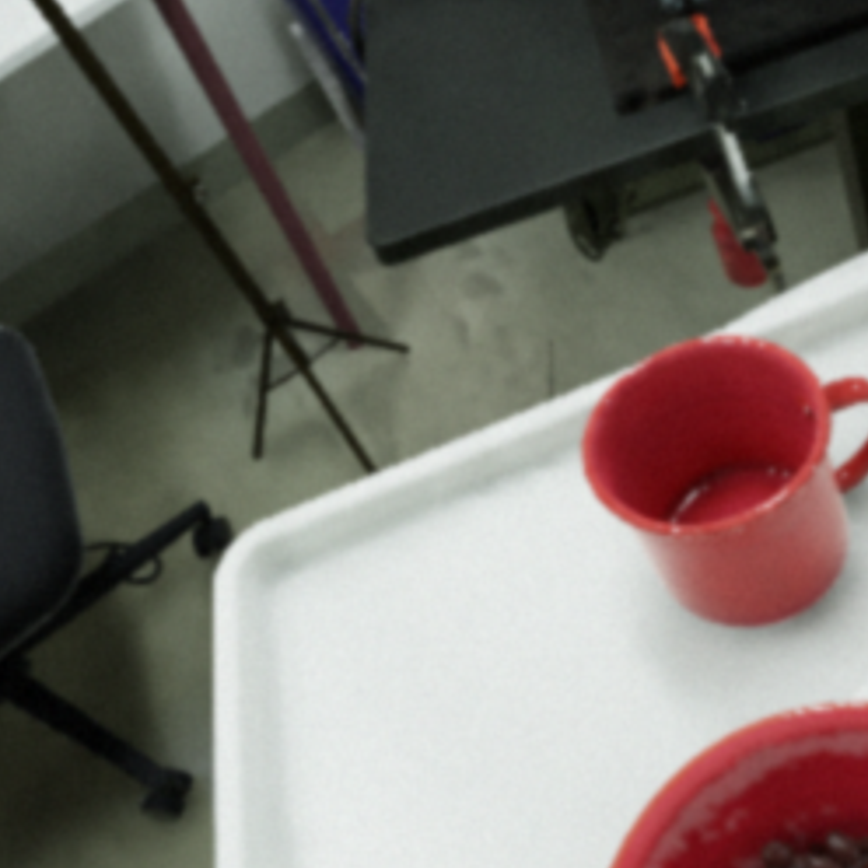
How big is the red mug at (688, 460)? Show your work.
Real size ≈ 10.6 cm
Edges: (588, 420), (850, 525)
Size in pixels = √((850 - 588)² + (525 - 420)²) = 282 px
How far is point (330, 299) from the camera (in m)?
1.72
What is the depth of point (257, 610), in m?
0.52
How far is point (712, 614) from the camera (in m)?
0.42
